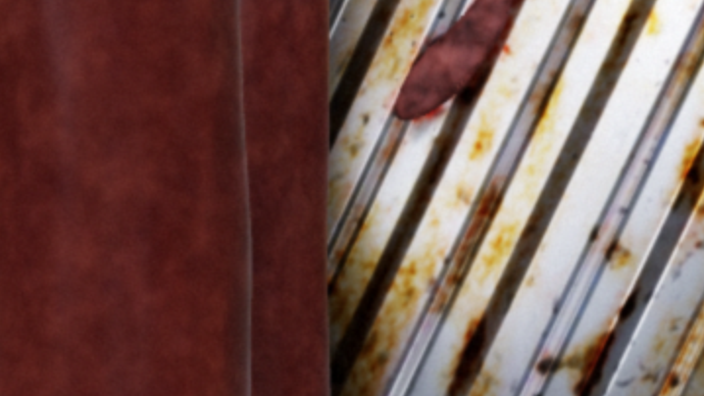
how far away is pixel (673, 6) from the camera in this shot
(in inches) 5.9
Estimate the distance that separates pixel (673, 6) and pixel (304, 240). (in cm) 4.4
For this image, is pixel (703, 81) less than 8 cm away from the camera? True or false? false
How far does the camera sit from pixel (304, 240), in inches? 5.7
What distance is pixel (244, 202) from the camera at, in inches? 3.4
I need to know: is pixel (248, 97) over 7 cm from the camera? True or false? true
